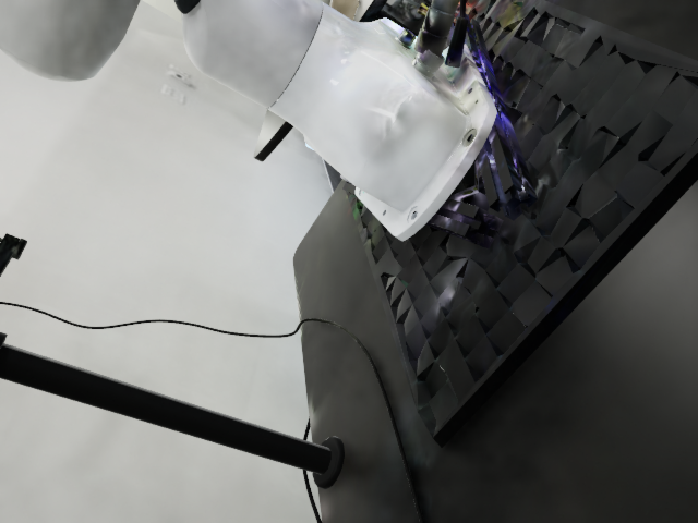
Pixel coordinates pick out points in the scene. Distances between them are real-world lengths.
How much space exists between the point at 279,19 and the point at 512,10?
0.813 feet

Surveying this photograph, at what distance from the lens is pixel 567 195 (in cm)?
42.4

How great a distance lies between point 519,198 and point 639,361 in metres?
0.16

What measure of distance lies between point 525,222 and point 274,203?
2358 millimetres

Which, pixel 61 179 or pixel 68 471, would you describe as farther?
pixel 61 179

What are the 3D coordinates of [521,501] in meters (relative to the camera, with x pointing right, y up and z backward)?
(0.103, -0.144, -0.365)

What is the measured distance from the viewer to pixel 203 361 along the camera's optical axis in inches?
62.86

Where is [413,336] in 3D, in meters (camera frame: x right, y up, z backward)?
(0.056, -0.064, -0.523)

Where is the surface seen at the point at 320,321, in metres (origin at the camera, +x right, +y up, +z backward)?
(-0.034, -0.072, -0.728)

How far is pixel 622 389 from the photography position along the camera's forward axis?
338 mm

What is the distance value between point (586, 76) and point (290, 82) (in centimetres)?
24.3

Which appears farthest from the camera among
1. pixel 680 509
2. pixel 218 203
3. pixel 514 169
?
pixel 218 203

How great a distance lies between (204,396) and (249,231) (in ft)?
3.23

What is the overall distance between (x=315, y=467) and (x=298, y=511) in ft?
2.94

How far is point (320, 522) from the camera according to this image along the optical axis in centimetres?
54.0

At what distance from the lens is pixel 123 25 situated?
0.53 meters

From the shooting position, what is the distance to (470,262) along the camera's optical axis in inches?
19.36

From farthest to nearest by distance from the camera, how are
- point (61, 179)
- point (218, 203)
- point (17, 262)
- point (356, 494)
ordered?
1. point (218, 203)
2. point (61, 179)
3. point (17, 262)
4. point (356, 494)

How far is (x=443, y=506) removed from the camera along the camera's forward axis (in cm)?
42.0

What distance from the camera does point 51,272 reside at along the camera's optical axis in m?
1.54

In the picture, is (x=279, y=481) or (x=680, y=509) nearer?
(x=680, y=509)

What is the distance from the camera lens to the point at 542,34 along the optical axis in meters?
0.55

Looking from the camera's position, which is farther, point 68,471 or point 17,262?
point 17,262
